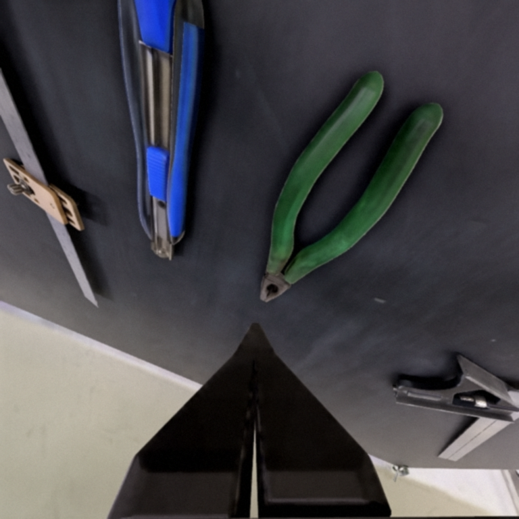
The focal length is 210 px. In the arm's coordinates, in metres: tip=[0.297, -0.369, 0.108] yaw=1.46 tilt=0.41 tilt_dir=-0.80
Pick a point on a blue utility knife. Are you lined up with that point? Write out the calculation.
Blue utility knife: at (165, 148)
Where the gripper would land: (277, 262)
Offset right in the image: about -0.075 m
Offset up in the image: about 0.069 m
Image right, in the arm's axes = (cos(yaw), sin(yaw)) = (cos(1.46), sin(1.46)) = (0.111, 0.994)
Image up, in the arm's axes = (-sin(yaw), cos(yaw)) = (-0.994, 0.111)
Move = offset right * image right + offset up * image up = -0.075 * (0.111, 0.994) + 0.069 * (-0.994, 0.111) = (-0.077, -0.067) m
Target = tip + move = (0.297, -0.369) + (-0.077, -0.067) = (0.220, -0.436) m
Length of the move = sqrt((-0.077)^2 + (-0.067)^2) = 0.102 m
Lined up (within 0.02 m)? 0.102 >= 0.02, so no
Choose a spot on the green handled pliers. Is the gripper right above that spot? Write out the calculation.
Green handled pliers: at (373, 81)
Where the gripper would land: (277, 262)
Offset right in the image: about 0.031 m
Offset up in the image: about 0.101 m
Image right, in the arm's axes = (cos(yaw), sin(yaw)) = (cos(1.46), sin(1.46)) = (0.111, 0.994)
Image up, in the arm's axes = (-sin(yaw), cos(yaw)) = (-0.994, 0.111)
Move = offset right * image right + offset up * image up = 0.031 * (0.111, 0.994) + 0.101 * (-0.994, 0.111) = (-0.097, 0.042) m
Target = tip + move = (0.297, -0.369) + (-0.097, 0.042) = (0.200, -0.327) m
Length of the move = sqrt((-0.097)^2 + 0.042^2) = 0.106 m
Lined up (within 0.02 m)? 0.106 >= 0.02, so no
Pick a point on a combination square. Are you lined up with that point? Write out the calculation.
Combination square: at (494, 413)
Where the gripper would land: (277, 262)
Offset right in the image: about 0.228 m
Offset up in the image: about -0.147 m
Image right, in the arm's axes = (cos(yaw), sin(yaw)) = (cos(1.46), sin(1.46)) = (0.111, 0.994)
Image up, in the arm's axes = (-sin(yaw), cos(yaw)) = (-0.994, 0.111)
Move = offset right * image right + offset up * image up = 0.228 * (0.111, 0.994) + (-0.147) * (-0.994, 0.111) = (0.171, 0.210) m
Target = tip + move = (0.297, -0.369) + (0.171, 0.210) = (0.468, -0.159) m
Length of the move = sqrt(0.171^2 + 0.210^2) = 0.271 m
Lined up (within 0.02 m)? 0.271 >= 0.02, so no
